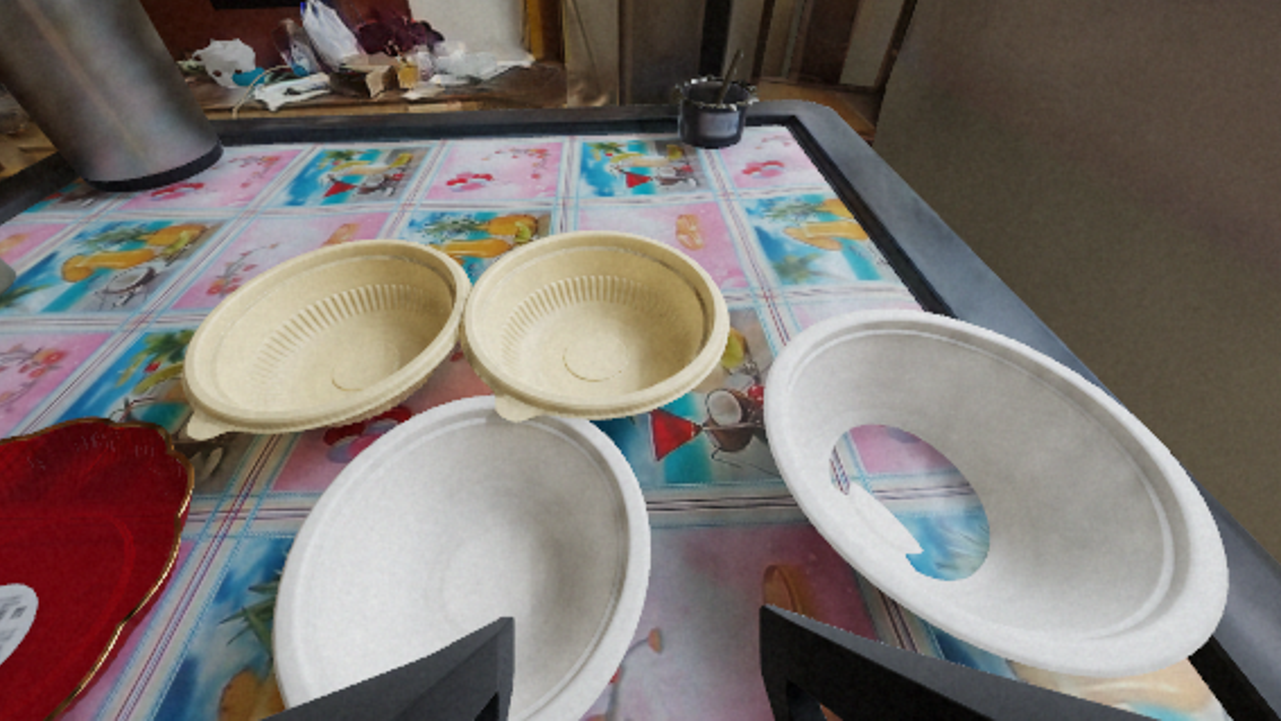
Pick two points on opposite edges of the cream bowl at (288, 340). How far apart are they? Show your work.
Actual size ≈ 14.3 cm
Edges: (185, 351), (460, 321)
Apparent size = √((460 − 185)² + (351 − 321)²) = 277 px
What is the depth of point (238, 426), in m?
0.22
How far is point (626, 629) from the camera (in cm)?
15.6
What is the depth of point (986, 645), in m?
0.14
